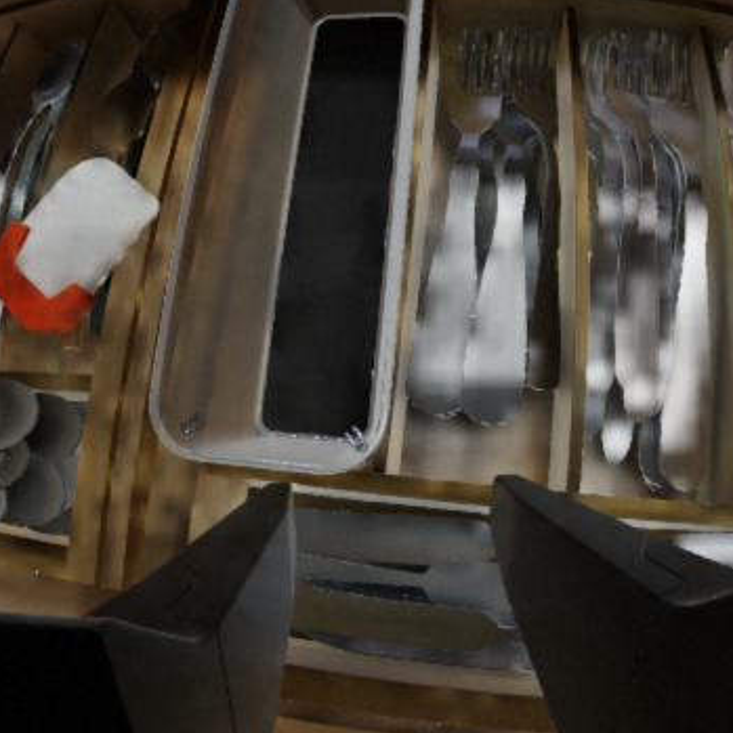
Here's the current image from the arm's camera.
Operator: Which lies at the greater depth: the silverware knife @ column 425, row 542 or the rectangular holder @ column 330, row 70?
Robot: the rectangular holder
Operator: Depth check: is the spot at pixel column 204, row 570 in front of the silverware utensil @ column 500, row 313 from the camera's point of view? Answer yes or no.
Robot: yes
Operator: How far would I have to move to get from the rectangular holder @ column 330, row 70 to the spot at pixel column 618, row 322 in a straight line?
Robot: 170 mm
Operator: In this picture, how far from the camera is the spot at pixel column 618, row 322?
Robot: 233 mm
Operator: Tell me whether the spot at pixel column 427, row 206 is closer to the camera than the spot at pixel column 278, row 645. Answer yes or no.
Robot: no
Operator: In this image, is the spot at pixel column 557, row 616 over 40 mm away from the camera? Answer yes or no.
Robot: yes
